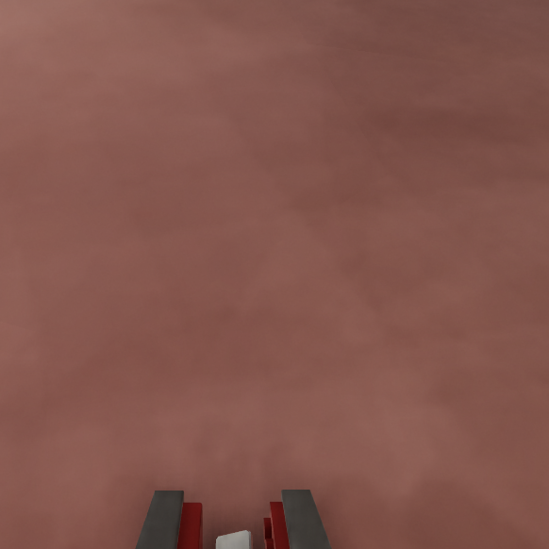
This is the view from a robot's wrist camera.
The surface at [175, 534] lies at roughly 69 millimetres from the camera.
The surface at [192, 524] lies at roughly 72 millimetres from the camera.
The surface at [303, 490] lies at roughly 80 millimetres from the camera.
The surface at [304, 524] lies at roughly 73 millimetres from the camera.
